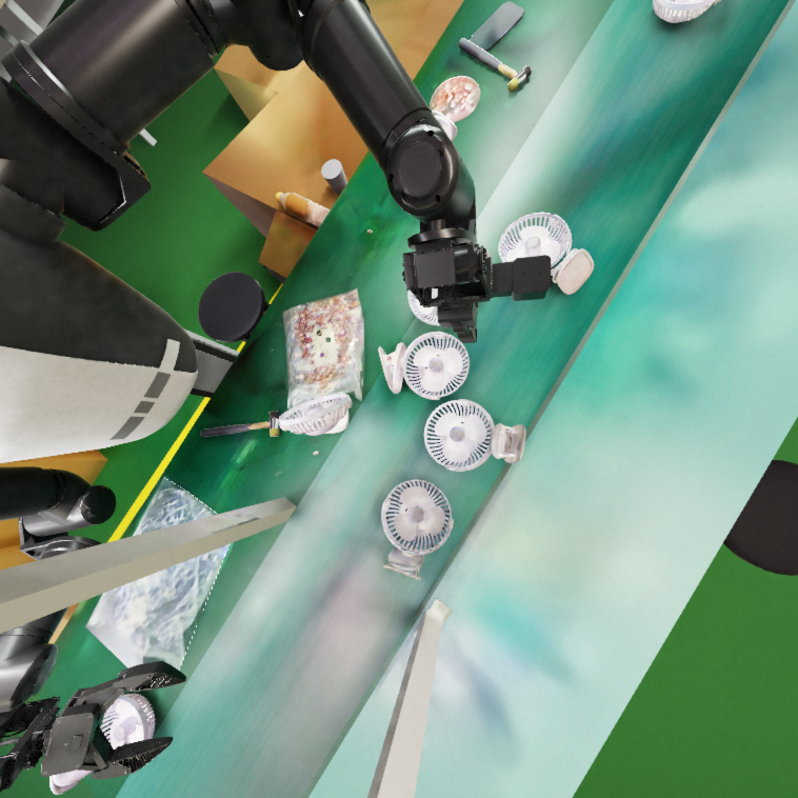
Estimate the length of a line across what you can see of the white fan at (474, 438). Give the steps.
Real size ≈ 13.9 cm
Opposite edges: (474, 402), (474, 468)
Apparent size = 468 - 402 = 66 px
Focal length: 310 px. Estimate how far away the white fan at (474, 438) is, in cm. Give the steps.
Depth = focal length × real size / apparent size = 310 × 13.9 / 66 = 65.3 cm
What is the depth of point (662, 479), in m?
0.634
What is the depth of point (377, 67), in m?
0.307
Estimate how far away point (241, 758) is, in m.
0.716
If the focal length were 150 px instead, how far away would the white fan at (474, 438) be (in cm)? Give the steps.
Depth = focal length × real size / apparent size = 150 × 13.9 / 66 = 31.6 cm
